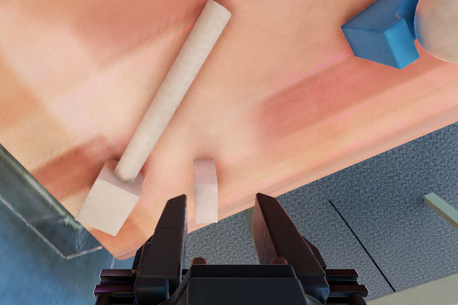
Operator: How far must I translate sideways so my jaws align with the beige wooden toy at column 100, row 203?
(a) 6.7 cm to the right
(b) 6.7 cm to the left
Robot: b
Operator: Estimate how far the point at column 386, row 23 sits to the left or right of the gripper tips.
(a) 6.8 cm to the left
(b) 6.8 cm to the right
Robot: b
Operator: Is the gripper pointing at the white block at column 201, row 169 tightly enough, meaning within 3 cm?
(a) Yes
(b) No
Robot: a
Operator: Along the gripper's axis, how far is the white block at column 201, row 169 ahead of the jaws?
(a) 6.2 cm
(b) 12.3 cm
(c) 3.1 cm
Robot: c
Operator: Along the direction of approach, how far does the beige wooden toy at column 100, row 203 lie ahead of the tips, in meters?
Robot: 0.014 m
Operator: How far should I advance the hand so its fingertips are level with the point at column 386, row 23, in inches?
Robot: 0.5 in
